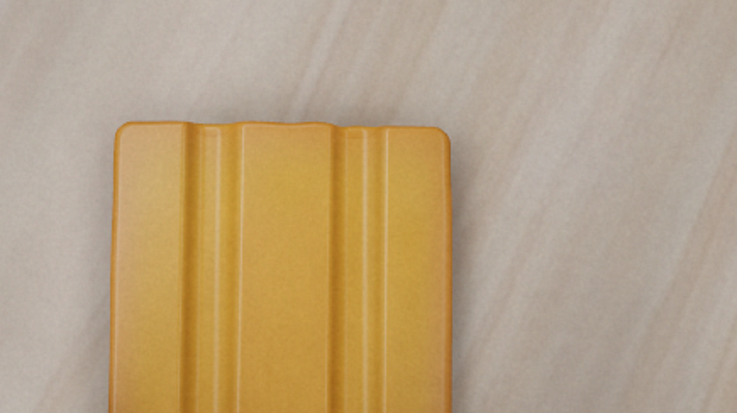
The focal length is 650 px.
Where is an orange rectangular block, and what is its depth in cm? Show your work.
Position in the image: (336, 354)
Opposite edges: (110, 338), (452, 338)
Span in pixels = 452 - 110 = 342 px
True span: about 7.0 cm
Distance from the camera = focal length * true span / span in pixels = 650 * 7.0 / 342 = 13.3 cm
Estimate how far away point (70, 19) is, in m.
0.164
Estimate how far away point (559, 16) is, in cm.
16.8
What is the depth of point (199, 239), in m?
0.136
